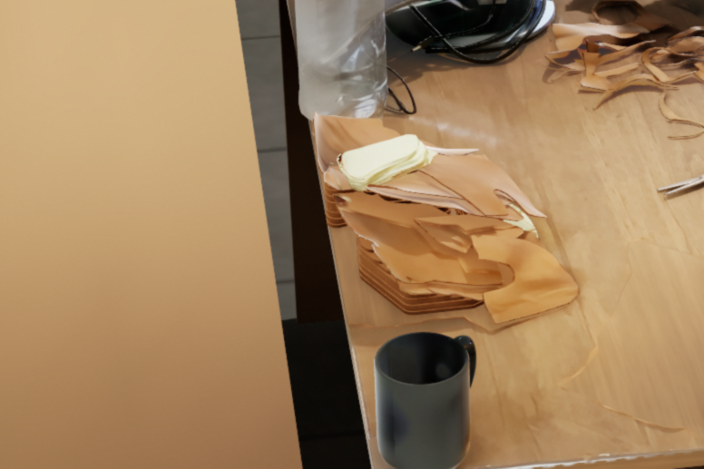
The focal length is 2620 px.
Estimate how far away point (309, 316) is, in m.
3.89
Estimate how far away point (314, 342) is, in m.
3.85
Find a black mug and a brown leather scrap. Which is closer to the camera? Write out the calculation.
Black mug: at (435, 403), depth ≈ 232.0 cm
Brown leather scrap: at (650, 17), depth ≈ 312.1 cm
Compare the depths: 232.0 < 312.1
Closer: black mug
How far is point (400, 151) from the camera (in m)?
2.68
